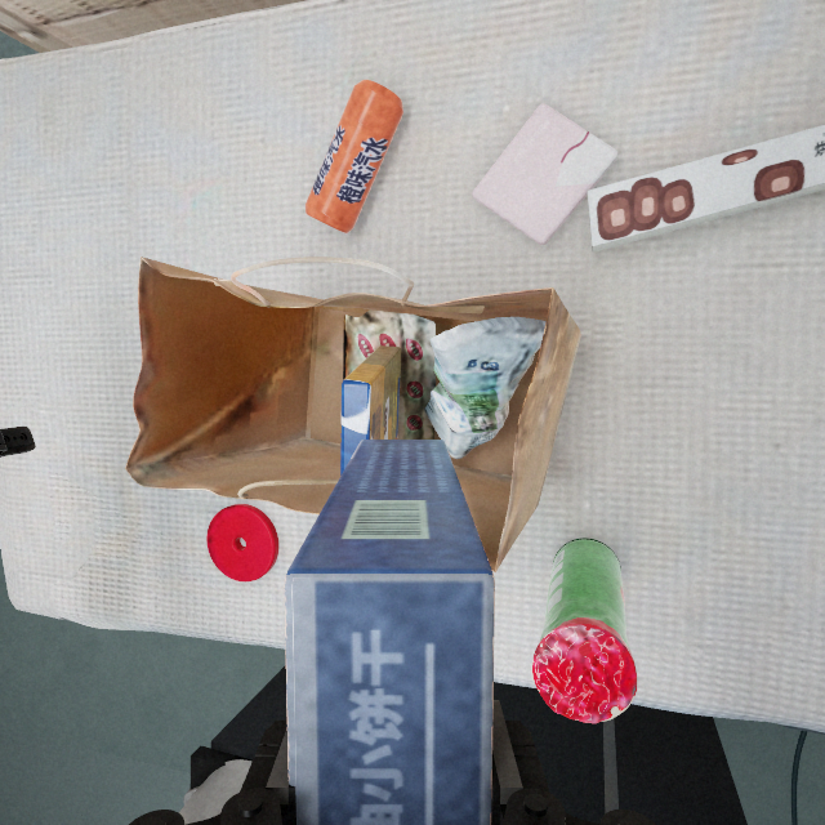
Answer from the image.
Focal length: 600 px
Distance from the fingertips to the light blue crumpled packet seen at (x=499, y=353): 35.2 centimeters.
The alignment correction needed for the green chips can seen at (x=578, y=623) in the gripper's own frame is 11.8 centimeters right and 7.7 centimeters down.
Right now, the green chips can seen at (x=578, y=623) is 28.0 centimeters from the gripper tips.
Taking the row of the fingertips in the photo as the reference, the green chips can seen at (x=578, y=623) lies above it.
